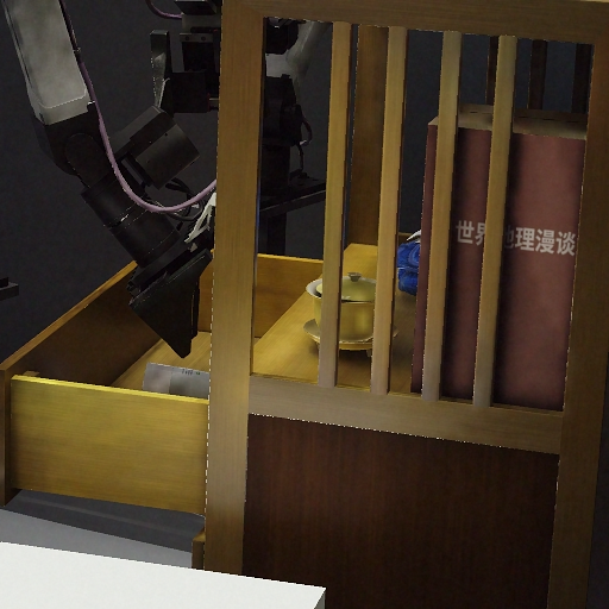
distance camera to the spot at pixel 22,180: 3.41 m
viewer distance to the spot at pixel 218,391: 1.98 m
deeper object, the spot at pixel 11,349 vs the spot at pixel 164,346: the spot at pixel 11,349
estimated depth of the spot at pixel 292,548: 2.01 m
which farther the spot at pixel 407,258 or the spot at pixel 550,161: the spot at pixel 407,258
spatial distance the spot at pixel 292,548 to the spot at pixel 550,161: 0.45 m
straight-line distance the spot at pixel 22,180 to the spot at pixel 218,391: 1.51 m
